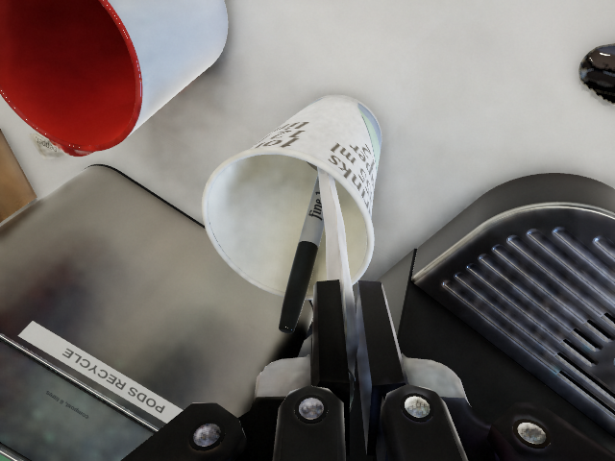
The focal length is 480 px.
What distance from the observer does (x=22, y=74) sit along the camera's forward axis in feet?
0.829

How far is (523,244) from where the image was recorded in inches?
11.22

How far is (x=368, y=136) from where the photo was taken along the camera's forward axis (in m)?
0.277

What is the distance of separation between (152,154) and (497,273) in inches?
10.63

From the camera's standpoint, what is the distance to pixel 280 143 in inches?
8.87

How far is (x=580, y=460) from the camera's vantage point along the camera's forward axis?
7.7cm

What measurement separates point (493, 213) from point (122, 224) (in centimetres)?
26.4

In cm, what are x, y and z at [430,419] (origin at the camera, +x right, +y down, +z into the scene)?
(2.1, 3.3, 8.4)

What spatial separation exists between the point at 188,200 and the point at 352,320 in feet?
0.990

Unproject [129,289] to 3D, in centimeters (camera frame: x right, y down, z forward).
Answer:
(-12.3, 4.1, 33.2)

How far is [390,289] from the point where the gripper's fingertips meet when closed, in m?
0.221

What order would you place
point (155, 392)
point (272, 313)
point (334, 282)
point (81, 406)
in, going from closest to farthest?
point (334, 282), point (81, 406), point (155, 392), point (272, 313)

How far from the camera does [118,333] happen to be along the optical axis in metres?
0.308

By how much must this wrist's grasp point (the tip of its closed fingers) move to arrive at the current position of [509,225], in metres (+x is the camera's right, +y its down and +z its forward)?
(0.108, -0.025, 0.148)

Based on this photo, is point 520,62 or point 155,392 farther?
point 155,392

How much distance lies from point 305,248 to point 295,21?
14.1cm

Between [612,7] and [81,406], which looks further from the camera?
[81,406]

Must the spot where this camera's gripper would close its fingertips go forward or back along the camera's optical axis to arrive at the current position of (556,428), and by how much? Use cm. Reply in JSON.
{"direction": "back", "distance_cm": 4.9}

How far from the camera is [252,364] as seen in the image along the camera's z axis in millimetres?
342

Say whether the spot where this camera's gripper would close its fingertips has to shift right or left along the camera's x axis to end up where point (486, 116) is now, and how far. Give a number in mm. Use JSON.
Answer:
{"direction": "right", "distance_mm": 99}

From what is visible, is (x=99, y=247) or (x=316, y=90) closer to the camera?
(x=316, y=90)

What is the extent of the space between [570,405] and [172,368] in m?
0.280

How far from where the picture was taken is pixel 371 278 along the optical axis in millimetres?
387

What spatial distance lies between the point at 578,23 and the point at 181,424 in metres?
0.274

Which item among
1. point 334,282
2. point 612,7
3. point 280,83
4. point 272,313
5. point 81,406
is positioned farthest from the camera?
point 272,313

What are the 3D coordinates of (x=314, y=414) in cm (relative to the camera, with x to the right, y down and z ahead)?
(0.1, 3.2, 8.4)

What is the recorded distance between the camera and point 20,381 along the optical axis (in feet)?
0.861
